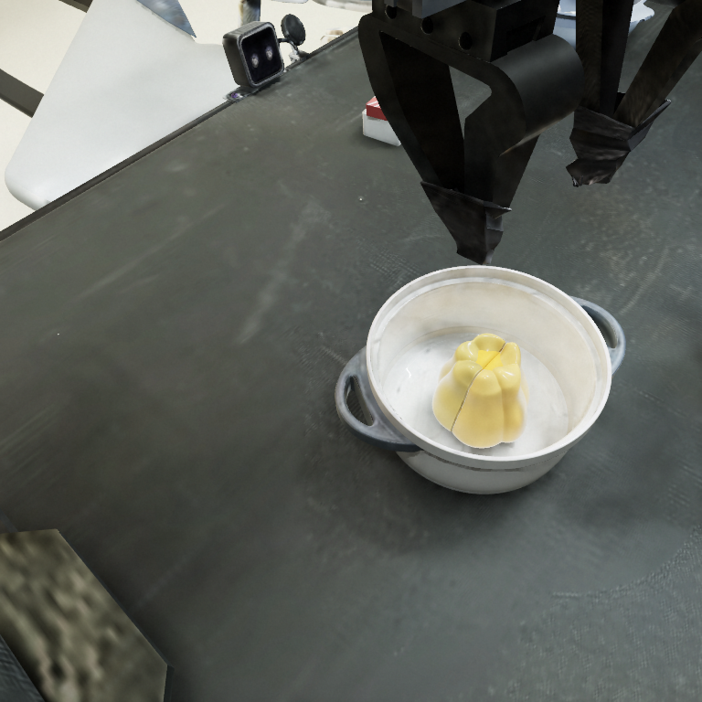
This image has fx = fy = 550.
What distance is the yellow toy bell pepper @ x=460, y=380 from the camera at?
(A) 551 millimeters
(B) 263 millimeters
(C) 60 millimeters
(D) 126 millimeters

B

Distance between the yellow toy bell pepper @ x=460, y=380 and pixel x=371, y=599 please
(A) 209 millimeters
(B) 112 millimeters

B

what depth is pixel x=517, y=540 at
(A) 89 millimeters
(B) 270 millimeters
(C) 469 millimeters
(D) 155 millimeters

B

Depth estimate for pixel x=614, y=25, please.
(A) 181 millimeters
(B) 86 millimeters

A

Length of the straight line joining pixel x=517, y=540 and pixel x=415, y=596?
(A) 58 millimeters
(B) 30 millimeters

A

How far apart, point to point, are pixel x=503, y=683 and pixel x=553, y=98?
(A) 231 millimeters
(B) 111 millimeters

A

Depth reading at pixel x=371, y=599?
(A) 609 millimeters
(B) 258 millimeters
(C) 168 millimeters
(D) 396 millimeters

B

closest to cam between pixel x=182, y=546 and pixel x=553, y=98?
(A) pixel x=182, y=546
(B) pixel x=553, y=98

B

